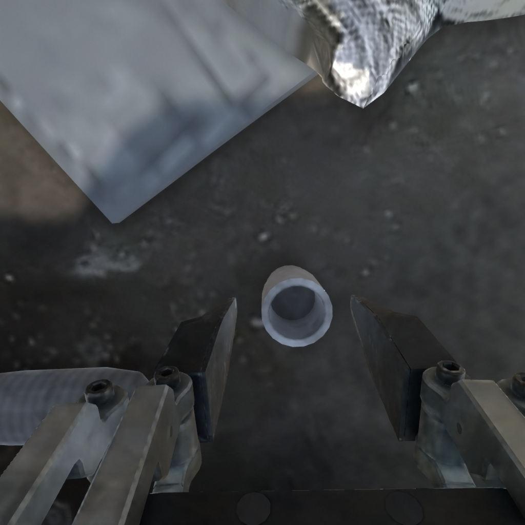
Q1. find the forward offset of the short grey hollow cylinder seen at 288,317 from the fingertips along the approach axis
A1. About 0.011 meters

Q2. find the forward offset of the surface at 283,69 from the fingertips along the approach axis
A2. About 0.038 meters

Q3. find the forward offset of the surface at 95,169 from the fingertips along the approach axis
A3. About 0.030 meters

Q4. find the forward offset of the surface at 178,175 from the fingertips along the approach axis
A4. About 0.033 meters

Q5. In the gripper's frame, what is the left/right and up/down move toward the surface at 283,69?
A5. Left 0.005 meters / up 0.091 meters

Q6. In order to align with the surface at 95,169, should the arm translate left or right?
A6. Left

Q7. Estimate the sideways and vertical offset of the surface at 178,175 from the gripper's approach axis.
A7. Left 0.052 meters / up 0.047 meters

